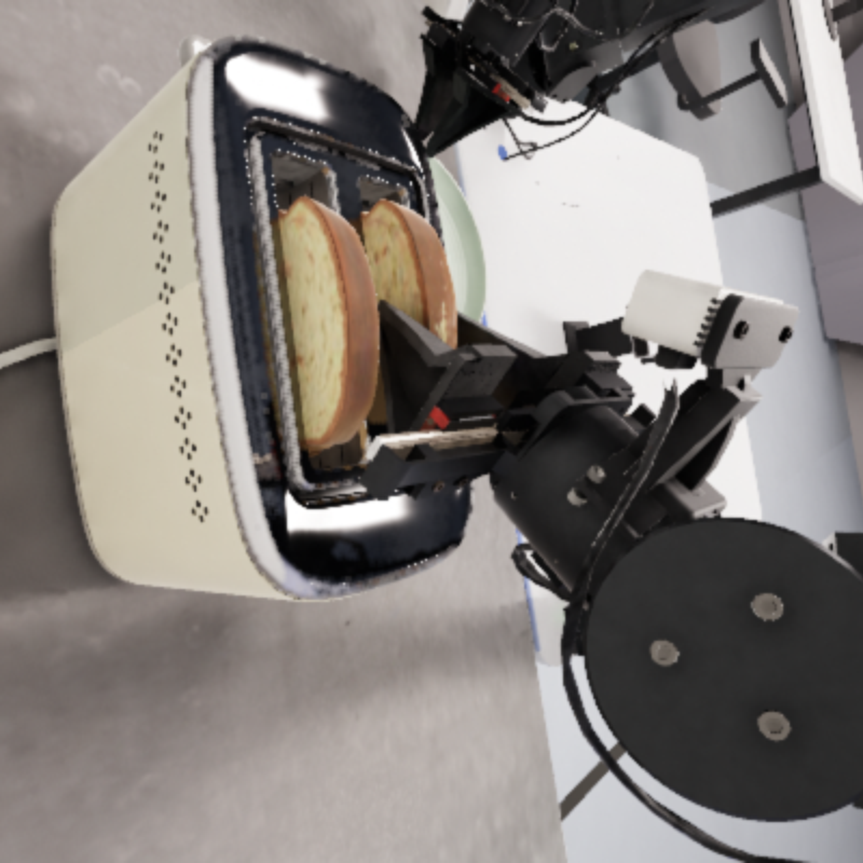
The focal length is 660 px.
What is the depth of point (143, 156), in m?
0.289
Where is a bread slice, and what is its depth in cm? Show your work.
Location: (344, 346)
Edge pixels: (321, 203), (349, 439)
Span in pixels = √((349 - 321)² + (439 - 203)²) = 238 px
True span ≈ 9.3 cm
Distance from the camera = focal length × true span / span in pixels = 660 × 9.3 / 238 = 25.8 cm
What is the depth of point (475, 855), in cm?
58.2
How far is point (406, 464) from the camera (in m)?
0.201
